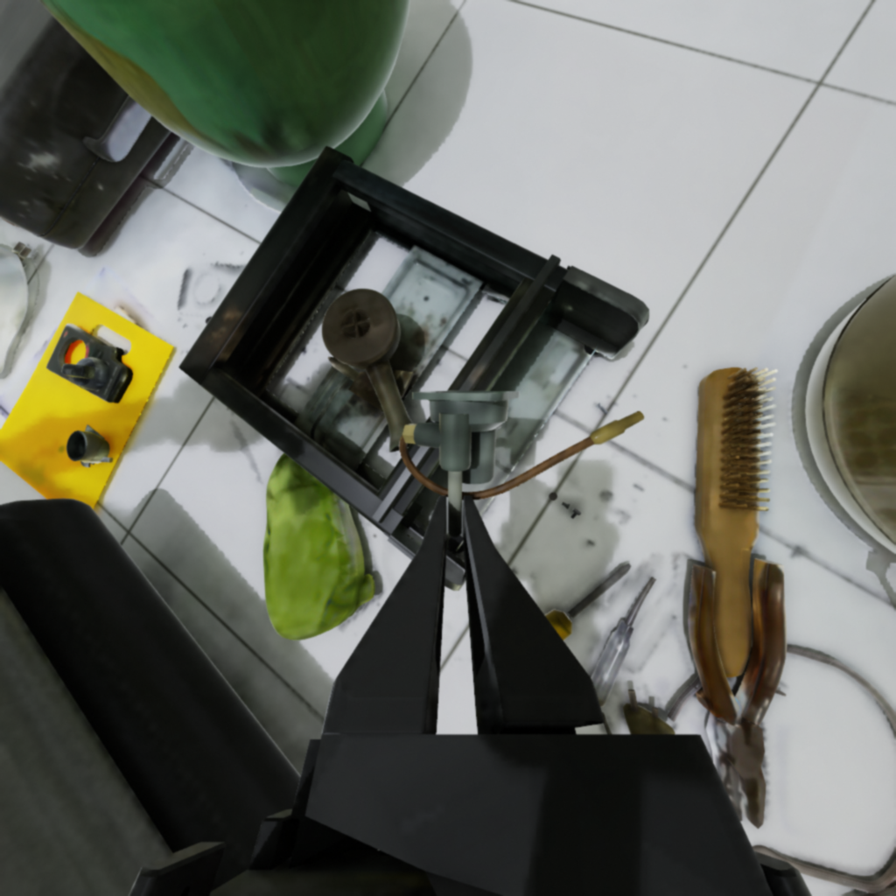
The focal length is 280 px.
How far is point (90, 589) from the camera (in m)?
0.23
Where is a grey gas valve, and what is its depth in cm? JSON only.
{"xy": [455, 417], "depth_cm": 10.7}
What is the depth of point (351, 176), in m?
0.26
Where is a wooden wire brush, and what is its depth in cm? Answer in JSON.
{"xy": [726, 467], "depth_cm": 23.6}
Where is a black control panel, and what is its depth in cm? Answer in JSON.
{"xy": [122, 378], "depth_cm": 35.9}
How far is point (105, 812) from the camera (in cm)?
16.2
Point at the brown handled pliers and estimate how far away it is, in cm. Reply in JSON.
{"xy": [738, 766], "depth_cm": 22.0}
